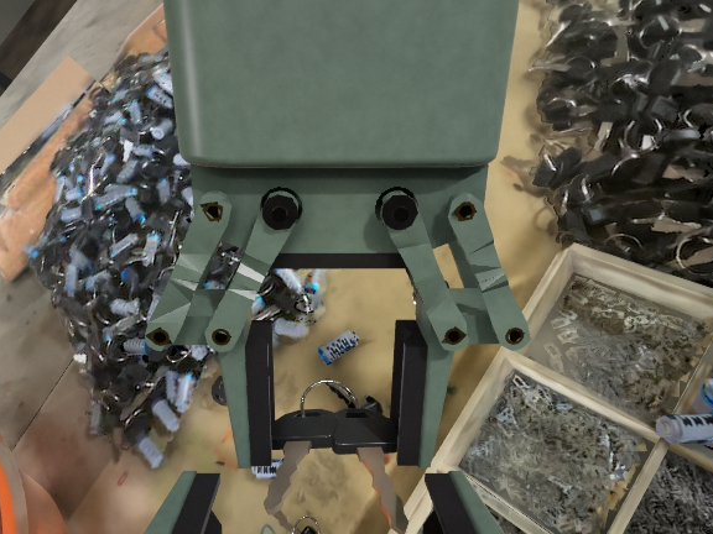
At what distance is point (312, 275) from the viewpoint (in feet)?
1.366

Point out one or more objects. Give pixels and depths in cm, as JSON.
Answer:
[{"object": "cream compartment tray", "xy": [505, 362], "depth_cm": 31.7}]

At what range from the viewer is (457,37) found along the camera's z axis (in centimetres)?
12.8

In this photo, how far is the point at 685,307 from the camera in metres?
0.308

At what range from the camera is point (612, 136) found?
0.375 m

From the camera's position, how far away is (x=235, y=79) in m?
0.127

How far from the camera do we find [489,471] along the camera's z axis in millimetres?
315

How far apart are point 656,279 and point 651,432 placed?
0.085 m

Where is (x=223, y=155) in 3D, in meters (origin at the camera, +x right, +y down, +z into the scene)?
(-0.037, -0.031, 0.133)

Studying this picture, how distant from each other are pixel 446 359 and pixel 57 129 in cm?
63.2

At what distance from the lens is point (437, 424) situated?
17.9cm

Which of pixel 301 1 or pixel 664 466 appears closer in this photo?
pixel 301 1

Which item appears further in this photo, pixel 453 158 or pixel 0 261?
pixel 0 261

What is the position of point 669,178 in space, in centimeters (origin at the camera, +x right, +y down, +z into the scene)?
(20.0, -5.7, 33.9)

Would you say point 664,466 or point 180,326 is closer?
point 180,326

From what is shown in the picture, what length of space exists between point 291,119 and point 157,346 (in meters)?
0.083

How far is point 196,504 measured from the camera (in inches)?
5.45

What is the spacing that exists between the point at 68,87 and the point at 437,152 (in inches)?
26.16
